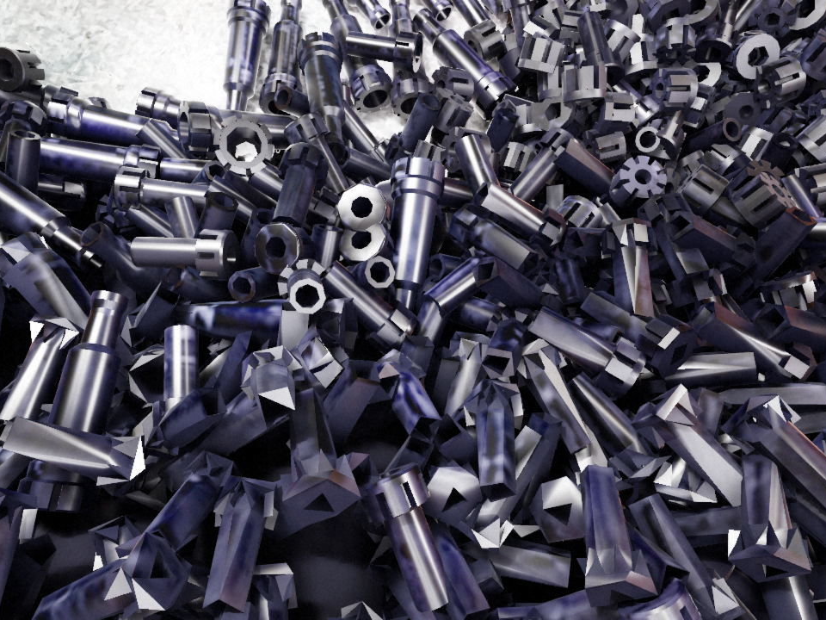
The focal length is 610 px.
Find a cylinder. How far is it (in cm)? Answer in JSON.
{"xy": [396, 495], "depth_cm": 17.2}
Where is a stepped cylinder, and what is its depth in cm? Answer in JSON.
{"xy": [240, 70], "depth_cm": 33.4}
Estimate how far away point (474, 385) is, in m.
0.229
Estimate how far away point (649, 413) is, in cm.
19.3
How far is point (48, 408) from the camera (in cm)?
21.4
